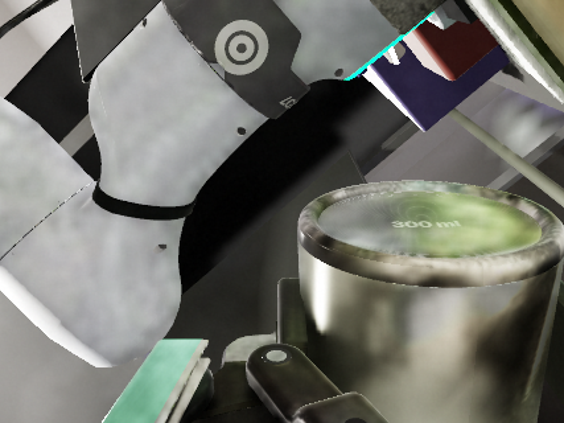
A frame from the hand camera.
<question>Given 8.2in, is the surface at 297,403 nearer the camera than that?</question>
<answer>Yes</answer>
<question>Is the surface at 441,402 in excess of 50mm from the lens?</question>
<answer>Yes</answer>
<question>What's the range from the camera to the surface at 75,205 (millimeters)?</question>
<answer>434mm</answer>
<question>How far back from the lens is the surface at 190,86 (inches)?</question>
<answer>15.0in</answer>
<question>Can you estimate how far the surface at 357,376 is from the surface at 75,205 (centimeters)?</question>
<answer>34.6cm</answer>
